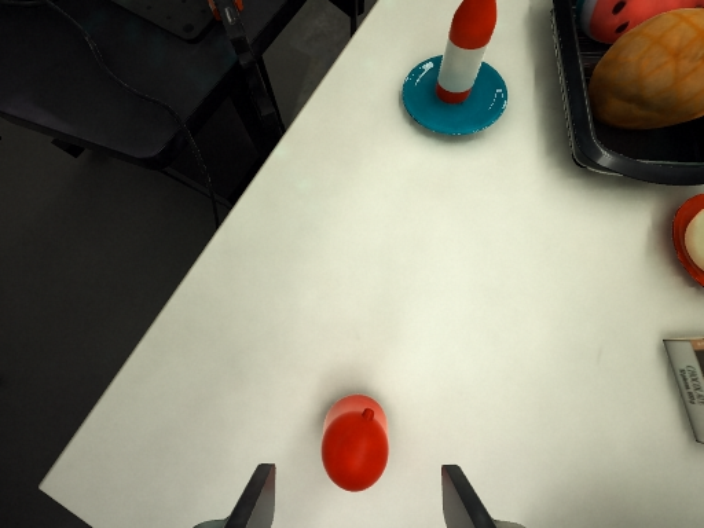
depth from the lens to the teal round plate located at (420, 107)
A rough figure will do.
About 27 cm.
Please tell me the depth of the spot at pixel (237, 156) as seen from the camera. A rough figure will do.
About 90 cm.
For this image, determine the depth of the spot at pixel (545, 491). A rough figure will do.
About 20 cm.
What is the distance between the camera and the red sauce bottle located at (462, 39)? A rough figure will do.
About 22 cm.
